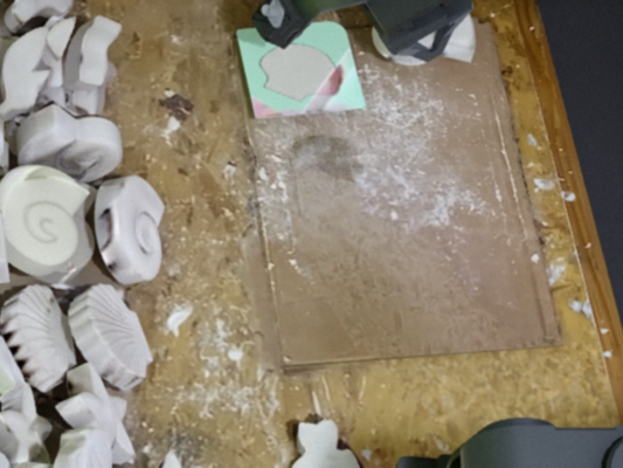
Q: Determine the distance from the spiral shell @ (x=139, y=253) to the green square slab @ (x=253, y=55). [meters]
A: 0.20 metres
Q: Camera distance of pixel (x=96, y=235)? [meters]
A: That's 1.33 metres.
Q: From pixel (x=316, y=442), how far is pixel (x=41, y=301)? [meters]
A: Somewhere around 0.20 metres.
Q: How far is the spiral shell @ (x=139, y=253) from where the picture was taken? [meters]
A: The depth is 1.34 metres.
